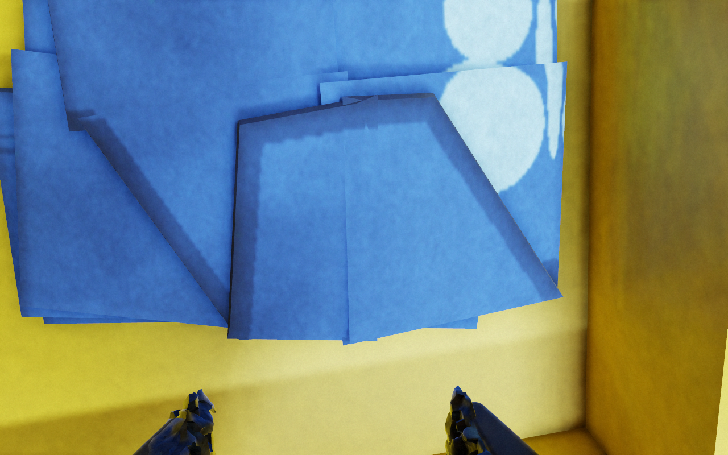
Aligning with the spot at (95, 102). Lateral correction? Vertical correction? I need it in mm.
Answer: 69 mm left, 39 mm up
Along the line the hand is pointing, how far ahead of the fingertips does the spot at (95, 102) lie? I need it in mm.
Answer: About 96 mm
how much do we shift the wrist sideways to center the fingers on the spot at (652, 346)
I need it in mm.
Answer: 109 mm right
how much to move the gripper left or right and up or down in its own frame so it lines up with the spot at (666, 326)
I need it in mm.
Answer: 109 mm right, 32 mm down
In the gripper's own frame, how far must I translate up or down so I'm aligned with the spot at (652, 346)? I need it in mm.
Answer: 44 mm down
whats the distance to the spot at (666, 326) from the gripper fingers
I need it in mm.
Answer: About 135 mm
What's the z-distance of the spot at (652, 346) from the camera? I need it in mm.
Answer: About 189 mm
